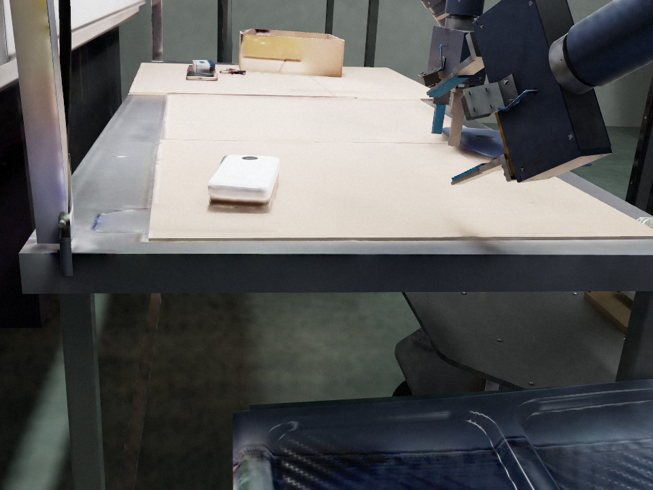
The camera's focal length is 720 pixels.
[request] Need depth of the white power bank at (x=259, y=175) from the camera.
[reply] About 32.4 in
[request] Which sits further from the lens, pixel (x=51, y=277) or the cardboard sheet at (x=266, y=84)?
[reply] The cardboard sheet at (x=266, y=84)
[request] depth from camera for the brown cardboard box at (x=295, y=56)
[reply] About 75.0 in
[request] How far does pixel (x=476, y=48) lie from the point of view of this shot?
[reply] About 27.2 in
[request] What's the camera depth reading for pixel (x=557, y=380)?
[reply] About 44.0 in
